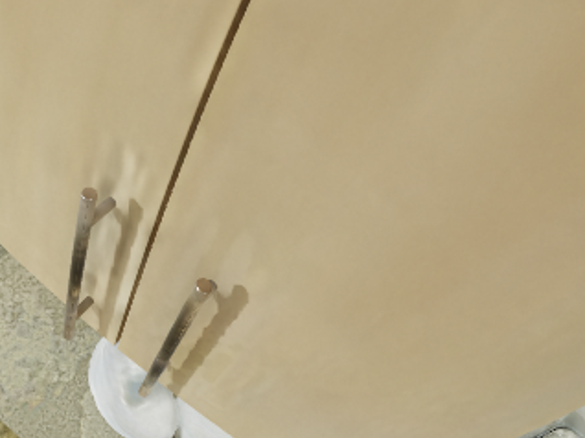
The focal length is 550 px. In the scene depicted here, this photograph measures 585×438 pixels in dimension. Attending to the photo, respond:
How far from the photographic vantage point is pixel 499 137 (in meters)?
0.219

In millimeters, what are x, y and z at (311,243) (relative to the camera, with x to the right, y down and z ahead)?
(11, 14, 309)

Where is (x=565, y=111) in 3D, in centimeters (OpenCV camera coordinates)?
(10.8, -4.3, 19.8)

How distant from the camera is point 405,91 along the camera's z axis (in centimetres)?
22.9

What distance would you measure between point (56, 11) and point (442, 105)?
0.769 feet

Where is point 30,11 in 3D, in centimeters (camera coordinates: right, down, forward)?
(-16.9, -13.2, 31.1)

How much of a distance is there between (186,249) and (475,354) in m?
0.198

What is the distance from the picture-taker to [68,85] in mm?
333

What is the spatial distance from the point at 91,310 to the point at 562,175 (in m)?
0.440

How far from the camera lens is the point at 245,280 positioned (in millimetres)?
358

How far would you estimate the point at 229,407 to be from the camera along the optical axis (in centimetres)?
48.5

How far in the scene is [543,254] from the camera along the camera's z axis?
24.1cm

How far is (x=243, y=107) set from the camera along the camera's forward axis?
0.905 feet

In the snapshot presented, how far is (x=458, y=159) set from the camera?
0.235m

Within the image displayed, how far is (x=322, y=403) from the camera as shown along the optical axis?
15.93 inches

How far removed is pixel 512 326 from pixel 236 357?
8.86 inches

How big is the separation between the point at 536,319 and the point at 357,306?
105 mm

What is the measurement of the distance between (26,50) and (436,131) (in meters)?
0.274
